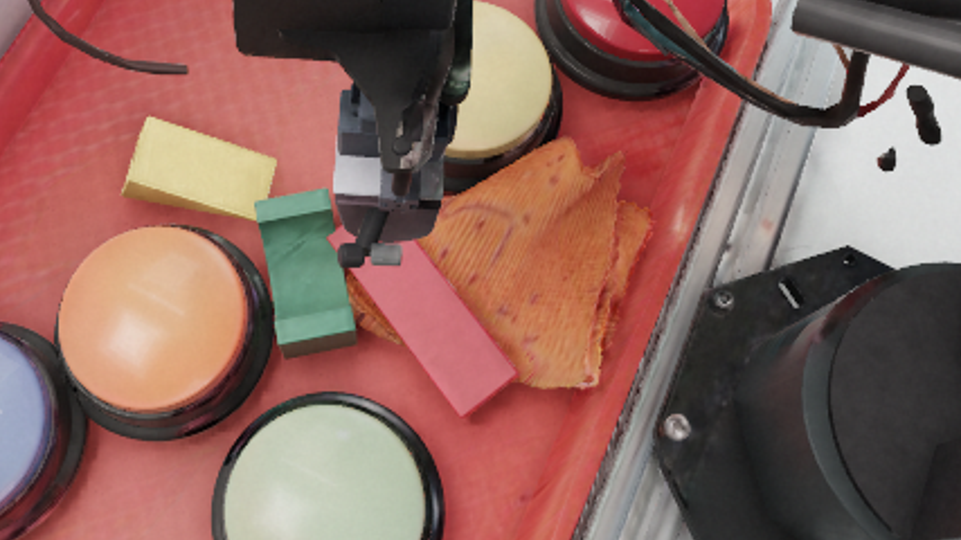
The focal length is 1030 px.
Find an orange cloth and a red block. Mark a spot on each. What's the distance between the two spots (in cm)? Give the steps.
Orange cloth: at (523, 223), depth ≈ 41.8 cm
Red block: at (448, 365), depth ≈ 40.2 cm
Difference in the image plane ≈ 6.3 cm
Depth difference = 41.8 − 40.2 = 1.6 cm
Total distance = √(difference in the image plane² + depth difference²) = √(6.3² + 1.6²) = 6.5 cm
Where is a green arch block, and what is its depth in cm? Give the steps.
Pixel: (298, 302)
Edge pixels: (289, 195), (319, 352)
Span in the image = √((319 − 289)² + (352 − 195)²) = 160 px
Actual span ≈ 6.4 cm
Distance = focal length × actual span ÷ span in the image = 1030 × 6.4 ÷ 160 = 41.2 cm
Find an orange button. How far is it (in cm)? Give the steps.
Pixel: (156, 356)
Edge pixels: (69, 379), (265, 281)
Span in the image = √((265 − 69)² + (379 − 281)²) = 219 px
Actual span ≈ 8.4 cm
Distance = focal length × actual span ÷ span in the image = 1030 × 8.4 ÷ 219 = 39.5 cm
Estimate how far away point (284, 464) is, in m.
0.36
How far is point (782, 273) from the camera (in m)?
0.40
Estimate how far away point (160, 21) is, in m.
0.48
